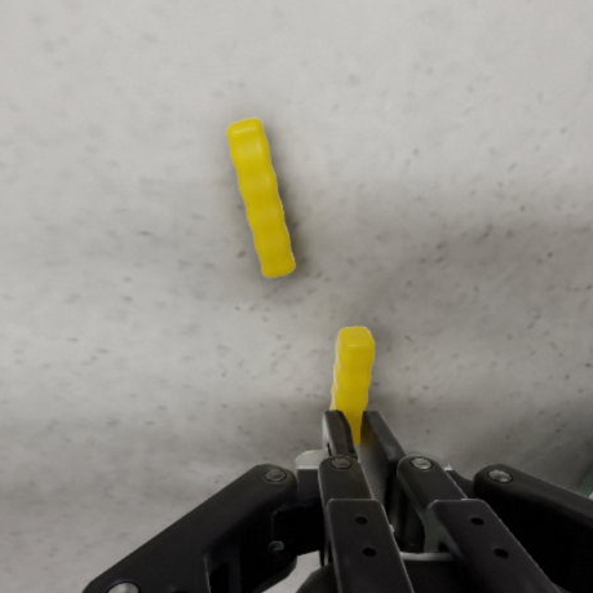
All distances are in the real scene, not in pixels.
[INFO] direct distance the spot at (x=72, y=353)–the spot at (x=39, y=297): 2.5cm.
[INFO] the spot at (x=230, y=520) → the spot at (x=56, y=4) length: 14.4cm.
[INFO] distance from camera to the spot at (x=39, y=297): 16.5cm.
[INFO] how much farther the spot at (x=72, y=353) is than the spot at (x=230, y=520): 8.1cm.
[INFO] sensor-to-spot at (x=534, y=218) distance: 16.9cm.
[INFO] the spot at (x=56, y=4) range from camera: 13.1cm.
